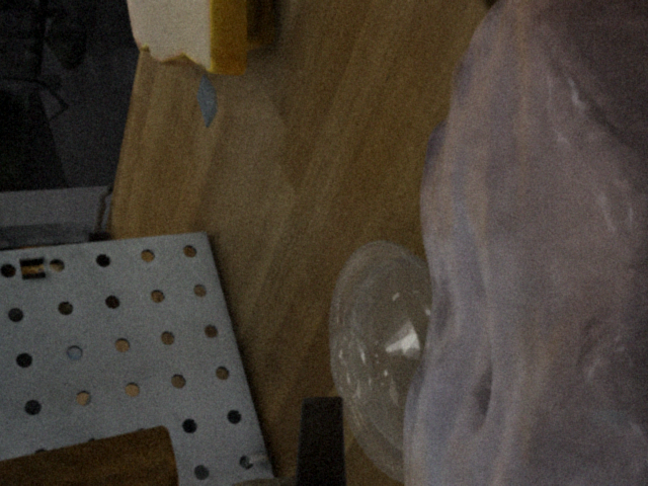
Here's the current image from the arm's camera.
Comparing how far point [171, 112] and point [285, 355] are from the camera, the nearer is point [285, 355].
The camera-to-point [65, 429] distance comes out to 45.5 cm.
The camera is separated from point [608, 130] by 14.4 cm.
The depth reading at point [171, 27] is 45.7 cm.
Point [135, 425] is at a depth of 46.9 cm.
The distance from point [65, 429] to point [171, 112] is 22.1 cm.
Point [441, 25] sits 32.1 cm from the camera.
